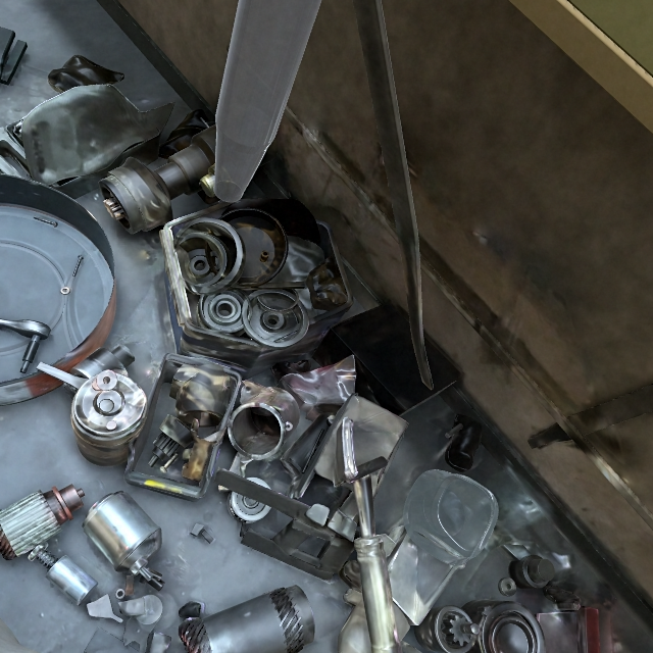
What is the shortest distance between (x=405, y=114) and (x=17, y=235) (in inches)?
22.40

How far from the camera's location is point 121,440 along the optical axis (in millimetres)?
621

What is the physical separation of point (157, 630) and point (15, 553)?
0.178 m

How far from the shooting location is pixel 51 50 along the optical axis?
983 mm

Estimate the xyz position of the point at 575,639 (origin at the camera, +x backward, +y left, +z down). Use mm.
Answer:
(-768, -346, 434)

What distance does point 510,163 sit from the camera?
61.2 cm

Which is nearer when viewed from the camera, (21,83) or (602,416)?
(602,416)

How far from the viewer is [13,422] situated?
685 millimetres

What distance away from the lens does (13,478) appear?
0.657m

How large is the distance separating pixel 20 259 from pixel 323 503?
544 mm

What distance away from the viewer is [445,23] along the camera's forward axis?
23.15 inches

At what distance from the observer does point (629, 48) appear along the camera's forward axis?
0.349 metres

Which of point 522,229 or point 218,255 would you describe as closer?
point 522,229

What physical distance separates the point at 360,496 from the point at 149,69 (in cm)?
86.5

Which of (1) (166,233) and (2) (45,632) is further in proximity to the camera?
(1) (166,233)

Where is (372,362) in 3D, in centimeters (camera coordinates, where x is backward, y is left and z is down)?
(-78.3, -6.6, 5.1)

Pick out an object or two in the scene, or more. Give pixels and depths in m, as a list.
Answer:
- metal bracket (296, 530): 0.677 m
- round metal housing (109, 412): 0.611 m
- steel ratchet (43, 331): 0.722 m

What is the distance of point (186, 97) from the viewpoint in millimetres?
1010
